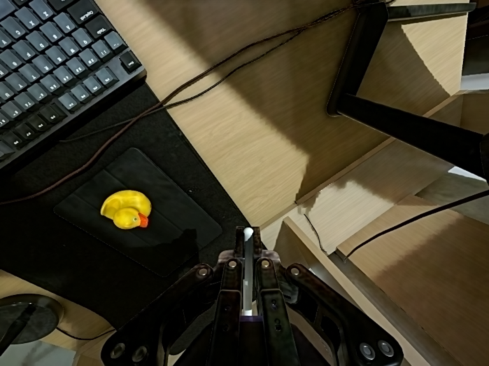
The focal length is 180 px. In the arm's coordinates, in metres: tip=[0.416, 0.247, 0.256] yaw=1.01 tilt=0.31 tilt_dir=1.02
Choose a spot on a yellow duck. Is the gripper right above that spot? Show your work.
Yellow duck: at (125, 211)
Spot straight below the gripper: (211, 162)
Gap right in the image ≈ -0.147 m
Gap up in the image ≈ -0.046 m
Image right, in the arm's axes = (cos(yaw), sin(yaw)) = (cos(1.01), sin(1.01)) = (0.532, 0.847)
Image up, in the arm's axes = (-sin(yaw), cos(yaw)) = (-0.847, 0.532)
Move = gap right × image right + gap up × image up = -0.147 × (0.532, 0.847) + (-0.046) × (-0.847, 0.532) = (-0.039, -0.149) m
New position = tip + move = (0.416, 0.247) + (-0.039, -0.149) = (0.377, 0.098) m
Distance to move = √((-0.039)² + (-0.149)²) = 0.154 m
Lined up (within 0.02 m)? 0.154 ≥ 0.02, so no
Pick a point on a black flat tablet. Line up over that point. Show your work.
Black flat tablet: at (180, 216)
Spot straight below the gripper: (211, 162)
Gap right in the image ≈ -0.073 m
Gap up in the image ≈ -0.104 m
Image right, in the arm's axes = (cos(yaw), sin(yaw)) = (cos(1.01), sin(1.01)) = (0.532, 0.847)
Image up, in the arm's axes = (-sin(yaw), cos(yaw)) = (-0.847, 0.532)
Move = gap right × image right + gap up × image up = -0.073 × (0.532, 0.847) + (-0.104) × (-0.847, 0.532) = (0.049, -0.117) m
New position = tip + move = (0.416, 0.247) + (0.049, -0.117) = (0.465, 0.130) m
Distance to move = √(0.049² + (-0.117)²) = 0.127 m
Lined up already (within 0.02 m)? 0.127 ≥ 0.02, so no
